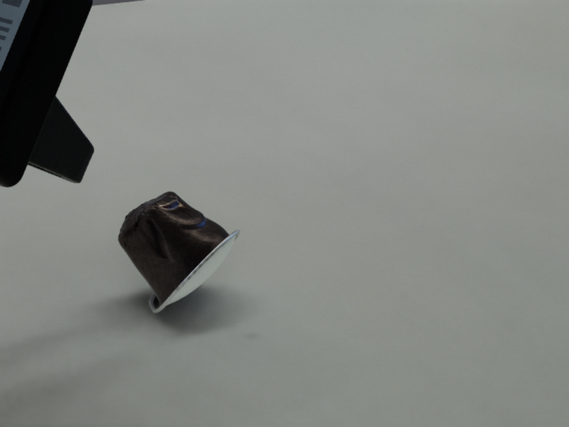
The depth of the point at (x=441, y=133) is 662 millimetres.
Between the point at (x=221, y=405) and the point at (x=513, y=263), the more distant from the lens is the point at (x=513, y=263).
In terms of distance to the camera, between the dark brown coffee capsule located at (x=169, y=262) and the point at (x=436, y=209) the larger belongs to the point at (x=436, y=209).
